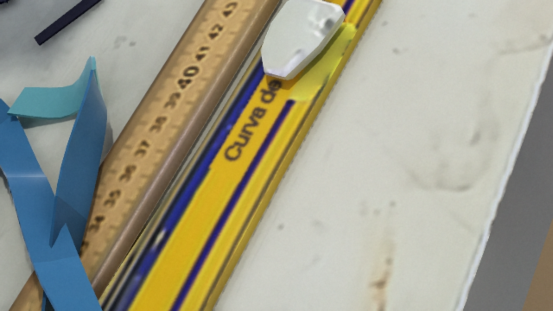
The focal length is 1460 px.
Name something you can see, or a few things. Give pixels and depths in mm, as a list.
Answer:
- blue tape measure (66, 220): 456 mm

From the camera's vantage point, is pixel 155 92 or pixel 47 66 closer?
pixel 155 92

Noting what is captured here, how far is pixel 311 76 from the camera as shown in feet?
1.529

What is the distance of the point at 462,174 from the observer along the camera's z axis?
1.363ft

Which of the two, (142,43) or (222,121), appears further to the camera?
(142,43)

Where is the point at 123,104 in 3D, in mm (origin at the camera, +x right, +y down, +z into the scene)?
(-53, -18, 509)

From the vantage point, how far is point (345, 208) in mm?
428

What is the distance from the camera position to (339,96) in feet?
1.509

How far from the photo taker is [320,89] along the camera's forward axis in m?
0.460

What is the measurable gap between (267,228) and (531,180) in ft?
0.261

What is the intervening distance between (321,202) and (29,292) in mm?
99

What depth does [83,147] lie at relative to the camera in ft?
1.557

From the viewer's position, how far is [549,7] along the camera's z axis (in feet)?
1.447

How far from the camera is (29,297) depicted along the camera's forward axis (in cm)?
45.9

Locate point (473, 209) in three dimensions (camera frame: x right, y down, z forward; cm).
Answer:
(5.4, 1.5, 40.5)

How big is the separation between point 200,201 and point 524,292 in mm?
105

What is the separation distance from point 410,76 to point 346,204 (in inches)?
1.92

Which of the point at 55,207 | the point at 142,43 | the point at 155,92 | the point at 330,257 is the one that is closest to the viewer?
the point at 330,257
